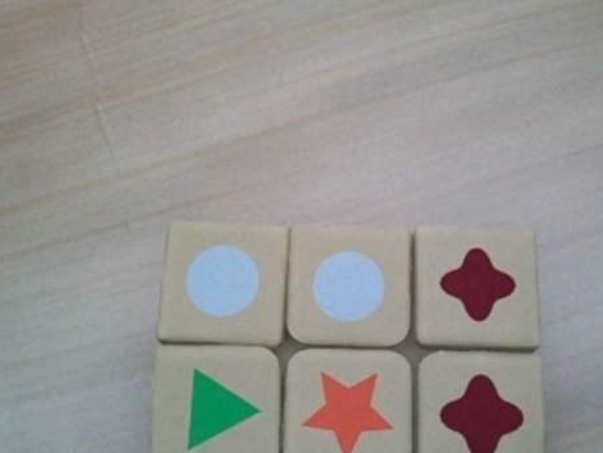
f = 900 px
**Question:** Next, the distance between the point at (31,424) and the point at (569,205).
1: 58 mm
2: 123 mm
3: 550 mm
4: 260 mm
**Answer:** 2: 123 mm

**Question:** Estimate the distance that separates the point at (482,116) and the point at (546,184).
1: 21 mm
2: 38 mm
**Answer:** 1: 21 mm

**Question:** Which one is closer to the lens, the point at (546,184) or the point at (366,388), in this image?
1: the point at (546,184)
2: the point at (366,388)
**Answer:** 2: the point at (366,388)

**Question:** Distance from the point at (602,37) to the point at (366,388)?
1: 54 mm
2: 120 mm
3: 263 mm
**Answer:** 2: 120 mm

**Question:** distance from camera to the point at (569,205)?
1: 93 mm
2: 44 mm
3: 196 mm
**Answer:** 3: 196 mm

